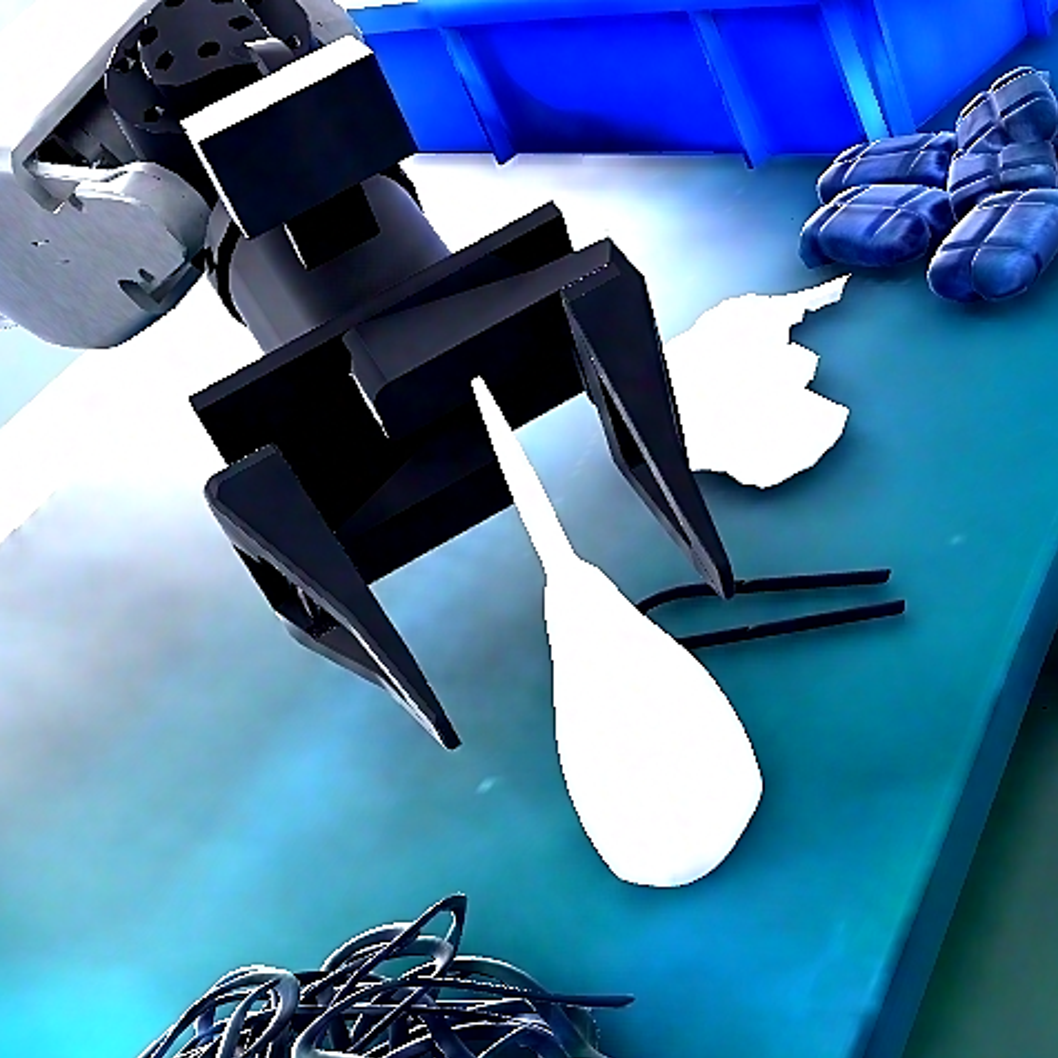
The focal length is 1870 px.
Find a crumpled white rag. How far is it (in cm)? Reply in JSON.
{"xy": [725, 421], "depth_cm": 52.9}
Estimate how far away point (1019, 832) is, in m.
0.392
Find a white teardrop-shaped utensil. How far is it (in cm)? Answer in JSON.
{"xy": [652, 816], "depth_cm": 38.6}
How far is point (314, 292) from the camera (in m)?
0.471
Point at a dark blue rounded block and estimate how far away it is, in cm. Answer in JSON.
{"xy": [974, 263], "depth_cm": 54.8}
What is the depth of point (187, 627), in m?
0.590
